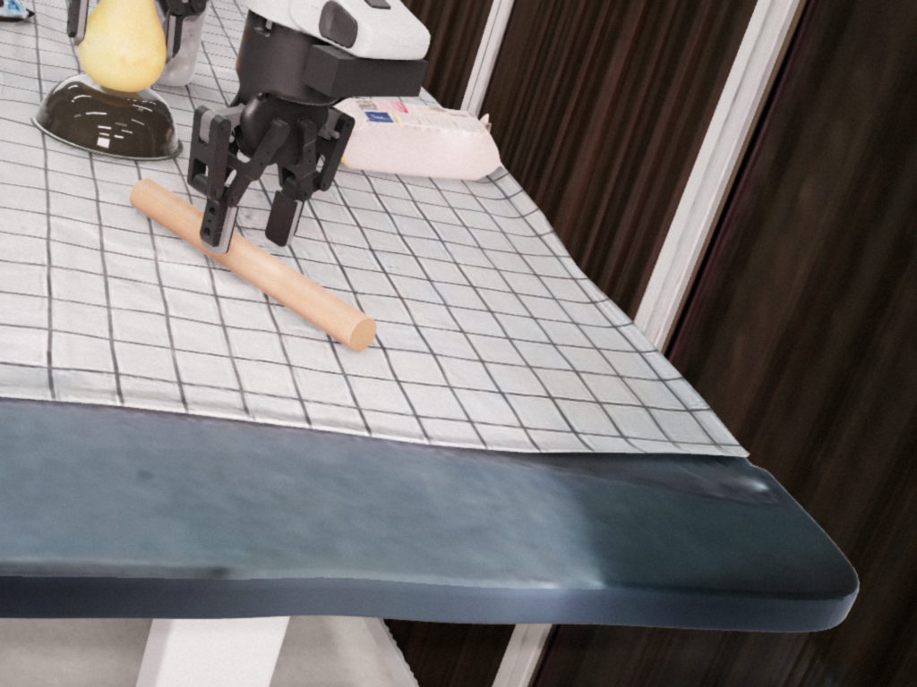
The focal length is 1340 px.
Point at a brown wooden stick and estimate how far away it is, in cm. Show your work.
Location: (143, 191)
Edges: (243, 278), (262, 249)
Apparent size = sqrt((262 - 243)^2 + (278 - 249)^2) = 35 px
Actual size ≈ 2.6 cm
Depth = focal length * actual size / apparent size = 1340 * 2.6 / 35 = 99.5 cm
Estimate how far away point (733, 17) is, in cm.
119.6
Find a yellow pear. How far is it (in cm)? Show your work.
Location: (135, 63)
Edges: (78, 46), (165, 46)
Apparent size = 165 - 78 = 87 px
Actual size ≈ 7.2 cm
Depth = focal length * actual size / apparent size = 1340 * 7.2 / 87 = 110.9 cm
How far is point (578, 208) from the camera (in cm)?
140.8
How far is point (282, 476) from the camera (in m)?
0.756
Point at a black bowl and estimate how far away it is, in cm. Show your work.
Location: (151, 134)
Edges: (41, 102), (177, 133)
Apparent size = sqrt((177 - 41)^2 + (133 - 102)^2) = 139 px
Actual size ≈ 11.6 cm
Depth = focal length * actual size / apparent size = 1340 * 11.6 / 139 = 111.8 cm
